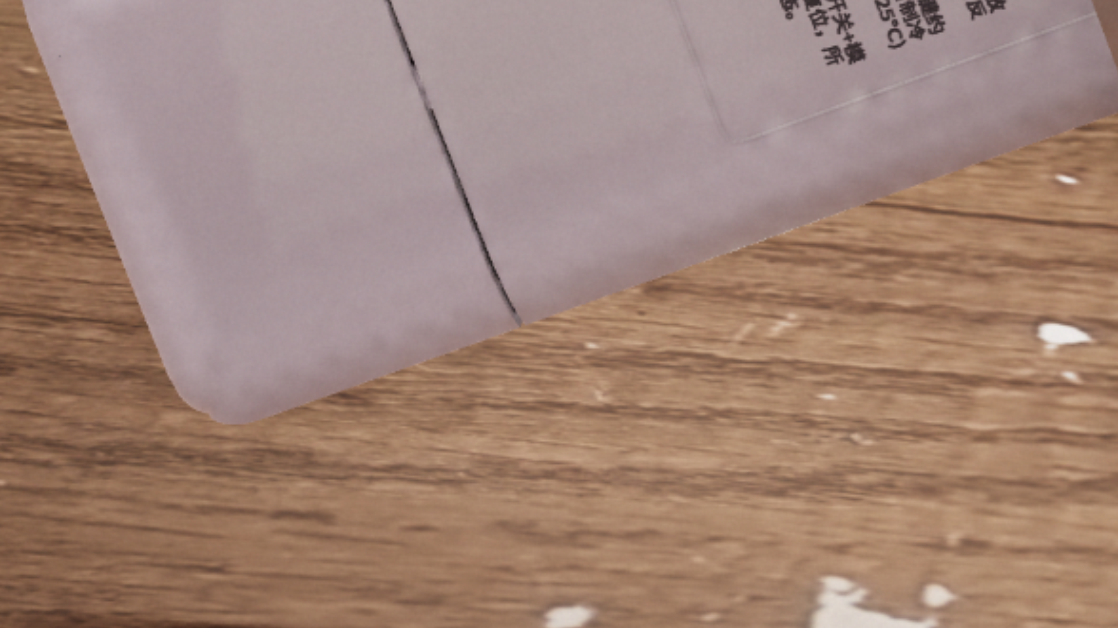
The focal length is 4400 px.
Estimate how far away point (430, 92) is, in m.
0.437
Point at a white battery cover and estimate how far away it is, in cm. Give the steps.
Position in the image: (173, 37)
Endpoints: (97, 197), (420, 78)
Apparent size = √((420 − 97)² + (197 − 78)²) = 344 px
True size ≈ 3.6 cm
Distance = focal length × true size / apparent size = 4400 × 3.6 / 344 = 46.0 cm
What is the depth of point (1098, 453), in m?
0.487
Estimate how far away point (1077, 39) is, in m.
0.433
